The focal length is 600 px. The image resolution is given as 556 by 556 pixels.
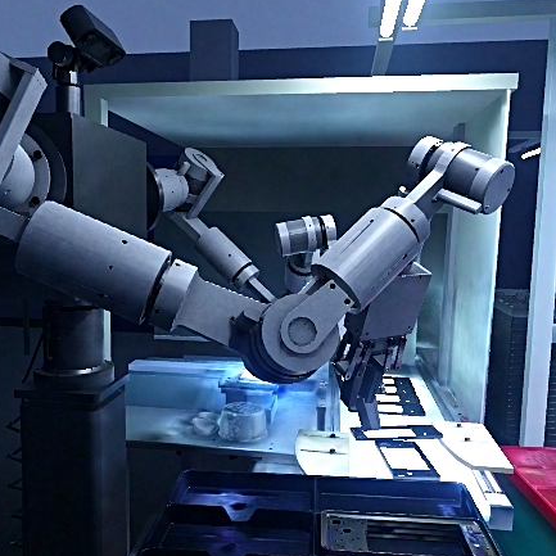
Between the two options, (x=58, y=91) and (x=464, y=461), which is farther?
(x=464, y=461)

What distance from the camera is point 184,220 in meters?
1.379

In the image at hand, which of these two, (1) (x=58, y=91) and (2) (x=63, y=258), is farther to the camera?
(1) (x=58, y=91)

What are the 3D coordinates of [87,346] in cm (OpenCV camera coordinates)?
(-31.3, 11.2, 96.3)

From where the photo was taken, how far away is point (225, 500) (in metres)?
0.737

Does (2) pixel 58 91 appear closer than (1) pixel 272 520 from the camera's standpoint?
No

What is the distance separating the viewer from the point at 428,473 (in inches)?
40.92

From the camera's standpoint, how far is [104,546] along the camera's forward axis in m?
0.973

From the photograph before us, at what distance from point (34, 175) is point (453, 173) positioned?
49.9cm

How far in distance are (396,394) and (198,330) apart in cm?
107.2

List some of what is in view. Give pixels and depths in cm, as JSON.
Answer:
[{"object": "black stacked trays", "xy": [242, 523], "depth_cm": 67.7}, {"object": "cream guide plate", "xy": [482, 456], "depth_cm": 110.4}]

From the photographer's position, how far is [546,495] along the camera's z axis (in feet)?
3.949

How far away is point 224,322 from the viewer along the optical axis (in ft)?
1.787

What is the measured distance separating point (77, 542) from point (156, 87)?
0.931 meters

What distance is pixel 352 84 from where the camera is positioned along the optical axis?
127.4cm

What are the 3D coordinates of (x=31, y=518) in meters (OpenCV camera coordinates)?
(-0.411, 0.400, 0.960)

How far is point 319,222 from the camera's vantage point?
3.523 ft

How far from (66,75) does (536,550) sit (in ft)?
3.663
